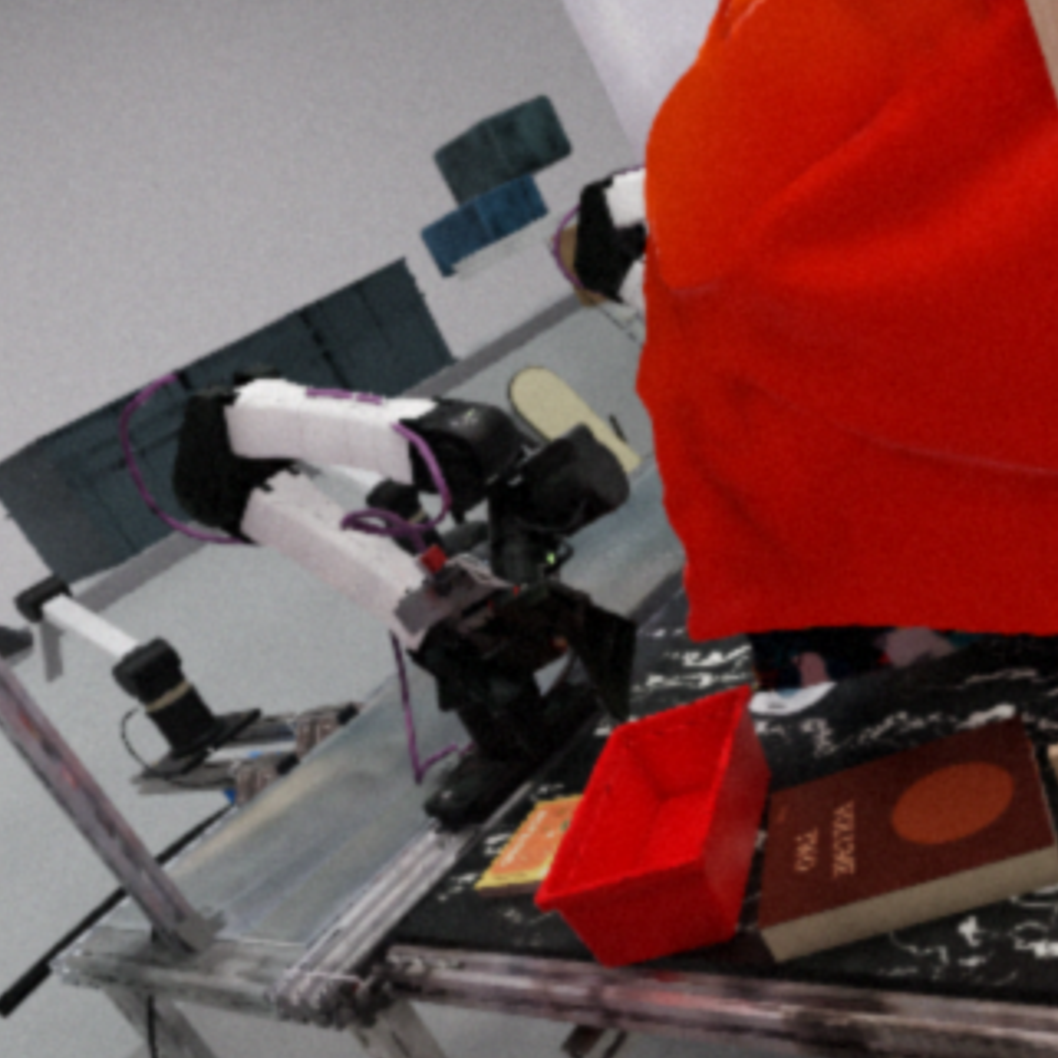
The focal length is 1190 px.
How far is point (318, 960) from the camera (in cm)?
96.0
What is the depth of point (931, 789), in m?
0.707
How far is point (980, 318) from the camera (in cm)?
58.4
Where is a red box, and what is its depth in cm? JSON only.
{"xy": [654, 894], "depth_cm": 70.6}
